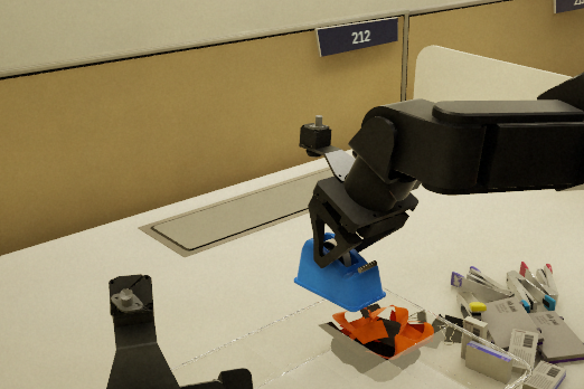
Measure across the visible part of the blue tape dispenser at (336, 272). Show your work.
Physical size ≈ 10.3 cm
Edge pixels: (301, 254), (384, 297)
Size in pixels = sqrt((384 - 301)^2 + (297 - 254)^2) = 93 px
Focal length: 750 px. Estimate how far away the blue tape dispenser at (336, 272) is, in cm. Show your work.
Distance from the camera = focal length * physical size / size in pixels = 750 * 10.3 / 93 = 83.1 cm
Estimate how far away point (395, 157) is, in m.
0.699
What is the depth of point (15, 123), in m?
1.106
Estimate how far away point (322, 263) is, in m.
0.804
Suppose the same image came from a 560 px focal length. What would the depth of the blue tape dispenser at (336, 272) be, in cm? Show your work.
Distance from the camera = focal length * physical size / size in pixels = 560 * 10.3 / 93 = 62.0 cm
